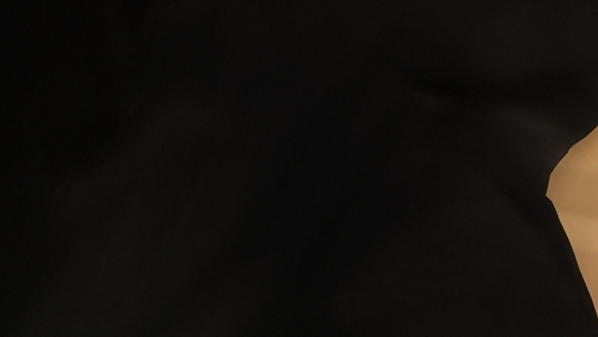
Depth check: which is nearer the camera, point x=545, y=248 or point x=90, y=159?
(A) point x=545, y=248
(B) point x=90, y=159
(A) point x=545, y=248
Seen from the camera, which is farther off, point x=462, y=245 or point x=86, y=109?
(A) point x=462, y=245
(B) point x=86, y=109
(B) point x=86, y=109
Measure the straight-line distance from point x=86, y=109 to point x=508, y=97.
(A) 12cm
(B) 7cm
(A) 12cm
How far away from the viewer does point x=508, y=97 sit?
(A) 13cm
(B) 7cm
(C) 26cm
(C) 26cm
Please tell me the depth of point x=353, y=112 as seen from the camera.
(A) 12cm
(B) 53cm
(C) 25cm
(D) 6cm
(C) 25cm
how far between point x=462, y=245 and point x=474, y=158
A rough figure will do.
3cm
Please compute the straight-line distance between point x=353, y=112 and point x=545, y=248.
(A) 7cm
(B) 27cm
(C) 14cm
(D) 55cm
(A) 7cm
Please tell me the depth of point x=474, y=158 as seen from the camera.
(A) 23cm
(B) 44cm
(A) 23cm
